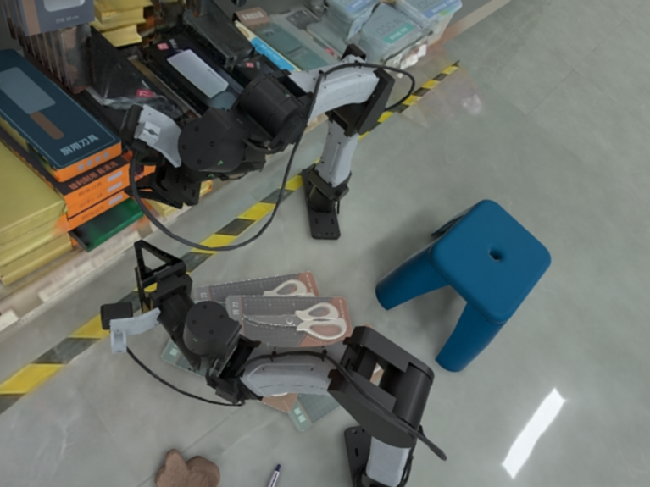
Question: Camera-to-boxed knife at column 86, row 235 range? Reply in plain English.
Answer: 79.2 centimetres from the camera.

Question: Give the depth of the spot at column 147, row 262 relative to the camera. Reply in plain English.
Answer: It's roughly 98.8 centimetres from the lens.

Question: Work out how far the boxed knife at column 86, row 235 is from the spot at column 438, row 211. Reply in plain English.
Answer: Around 86.9 centimetres, point to point.

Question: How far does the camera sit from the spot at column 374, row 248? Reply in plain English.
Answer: That's 118.5 centimetres.

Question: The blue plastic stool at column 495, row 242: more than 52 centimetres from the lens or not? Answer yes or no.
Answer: Yes.

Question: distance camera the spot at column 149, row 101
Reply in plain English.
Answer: 84.8 centimetres or so.

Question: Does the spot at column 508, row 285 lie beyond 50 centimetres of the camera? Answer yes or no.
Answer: Yes.

